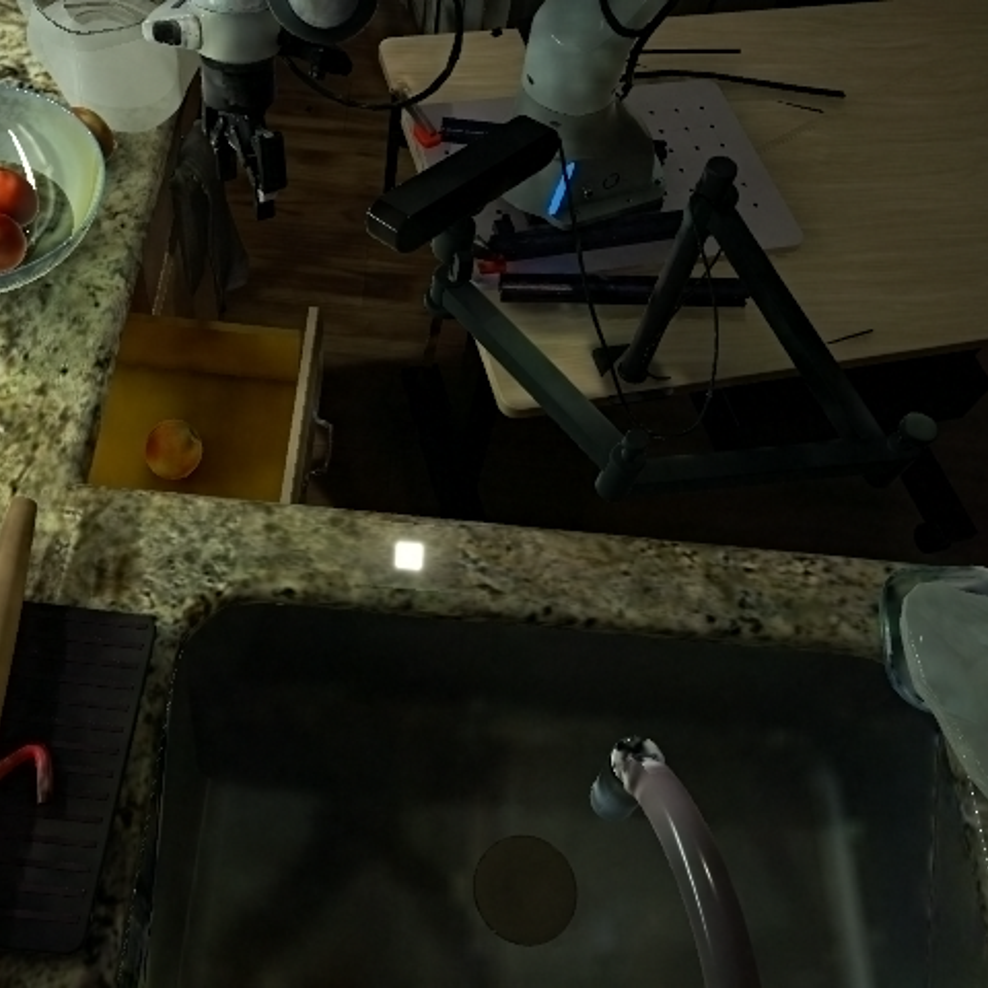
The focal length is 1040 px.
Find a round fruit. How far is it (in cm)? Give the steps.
Pixel: (180, 443)
Opposite edges: (172, 419), (172, 479)
Size in pixels = 479 - 419 = 60 px
Actual size ≈ 6.8 cm
Distance = focal length * actual size / size in pixels = 1040 * 6.8 / 60 = 117.9 cm
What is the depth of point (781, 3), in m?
2.161
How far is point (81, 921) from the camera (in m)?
0.810
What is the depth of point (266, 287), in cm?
235.0
